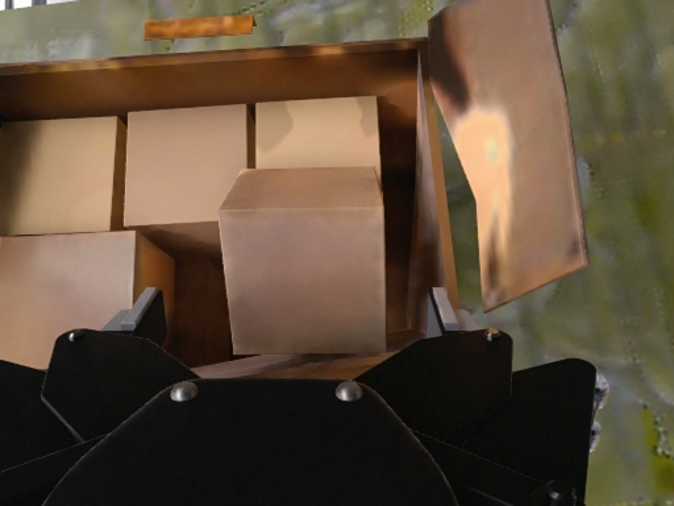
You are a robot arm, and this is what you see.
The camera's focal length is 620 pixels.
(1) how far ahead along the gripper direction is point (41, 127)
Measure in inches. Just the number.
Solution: 3.7
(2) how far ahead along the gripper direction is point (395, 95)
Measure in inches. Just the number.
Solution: 3.9
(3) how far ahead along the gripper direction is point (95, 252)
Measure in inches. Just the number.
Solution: 2.0
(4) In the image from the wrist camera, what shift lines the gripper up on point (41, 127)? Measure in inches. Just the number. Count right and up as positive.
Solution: -4.9, 1.6
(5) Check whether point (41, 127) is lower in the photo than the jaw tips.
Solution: no
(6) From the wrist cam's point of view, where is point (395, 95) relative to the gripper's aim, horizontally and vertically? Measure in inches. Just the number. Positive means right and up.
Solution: 1.6, 2.2
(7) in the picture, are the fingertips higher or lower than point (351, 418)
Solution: higher
